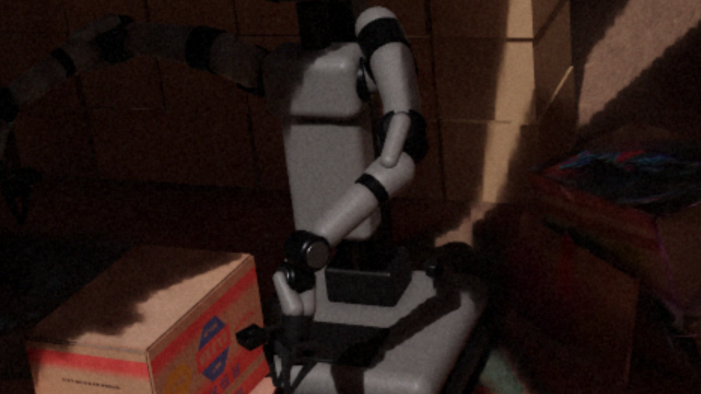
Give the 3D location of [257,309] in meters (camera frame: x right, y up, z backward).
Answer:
(-0.186, -0.226, -3.018)

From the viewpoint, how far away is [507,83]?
398.8 cm

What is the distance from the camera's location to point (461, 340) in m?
3.193

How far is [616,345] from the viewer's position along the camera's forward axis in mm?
3237

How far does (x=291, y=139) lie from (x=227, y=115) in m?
1.302

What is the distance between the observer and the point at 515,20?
388.8cm

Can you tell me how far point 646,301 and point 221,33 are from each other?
105.6 centimetres

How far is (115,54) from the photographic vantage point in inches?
119.31

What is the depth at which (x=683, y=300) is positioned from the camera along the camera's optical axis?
10.179 ft

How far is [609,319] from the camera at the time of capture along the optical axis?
10.627ft

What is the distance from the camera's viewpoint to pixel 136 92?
439.2 cm

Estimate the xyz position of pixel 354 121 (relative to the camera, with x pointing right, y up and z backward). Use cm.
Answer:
(0.7, 14.9, -297.4)

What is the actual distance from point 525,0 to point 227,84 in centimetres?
90.1

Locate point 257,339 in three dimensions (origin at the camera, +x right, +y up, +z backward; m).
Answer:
(-0.157, -0.241, -2.542)

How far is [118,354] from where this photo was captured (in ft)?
8.763
